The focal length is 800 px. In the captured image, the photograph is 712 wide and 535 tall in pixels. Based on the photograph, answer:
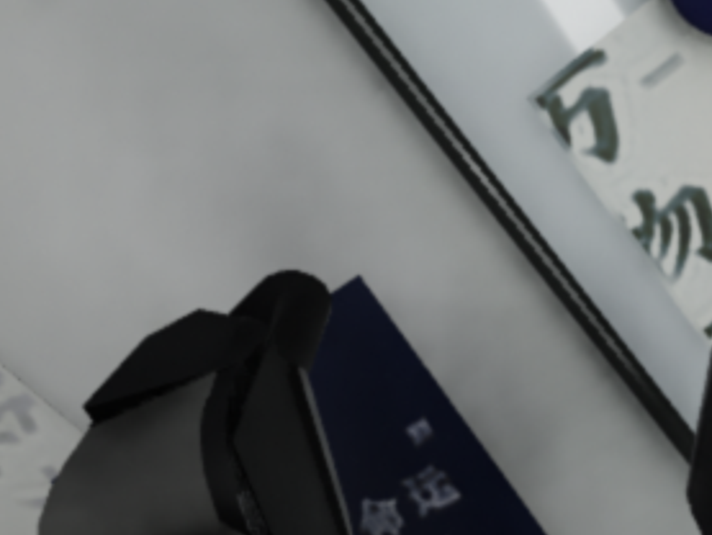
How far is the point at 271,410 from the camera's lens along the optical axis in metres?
0.10

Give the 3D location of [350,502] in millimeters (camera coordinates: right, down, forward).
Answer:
(0, 60, 206)

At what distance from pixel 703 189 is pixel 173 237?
0.408ft

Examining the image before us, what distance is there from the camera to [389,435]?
7.91 inches

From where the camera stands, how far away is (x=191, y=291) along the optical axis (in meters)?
0.21

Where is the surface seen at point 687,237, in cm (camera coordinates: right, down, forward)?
(7.6, -0.7, 17.2)

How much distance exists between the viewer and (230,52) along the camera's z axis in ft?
0.64

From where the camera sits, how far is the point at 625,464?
191 millimetres

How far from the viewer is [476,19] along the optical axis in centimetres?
17.6

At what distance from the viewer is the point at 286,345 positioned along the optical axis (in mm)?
102

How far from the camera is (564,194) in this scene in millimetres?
179

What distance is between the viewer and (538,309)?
18.9 centimetres

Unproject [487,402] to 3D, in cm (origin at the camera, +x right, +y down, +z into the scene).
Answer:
(3.3, 3.4, 19.6)

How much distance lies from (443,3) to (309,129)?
0.136 ft
